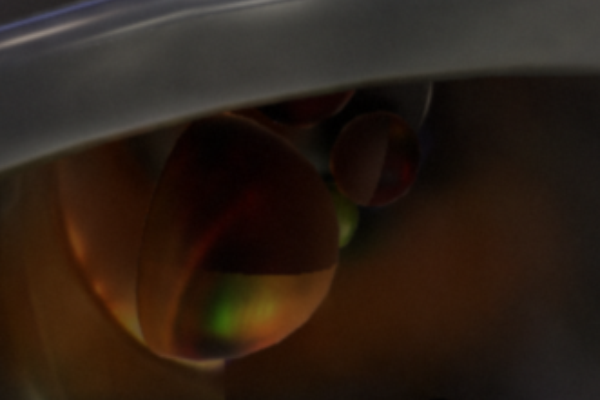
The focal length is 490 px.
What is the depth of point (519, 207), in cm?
13.8
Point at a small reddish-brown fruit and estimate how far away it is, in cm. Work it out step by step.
Location: (385, 143)
Edges: (341, 193), (409, 126)
Size in the image = sqrt((409 - 341)**2 + (193 - 126)**2) = 95 px
Physical size ~ 2.8 cm
Distance from the camera = focal length * physical size / size in the image = 490 * 2.8 / 95 = 14.4 cm
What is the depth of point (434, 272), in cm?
16.4
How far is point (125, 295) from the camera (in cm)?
15.7
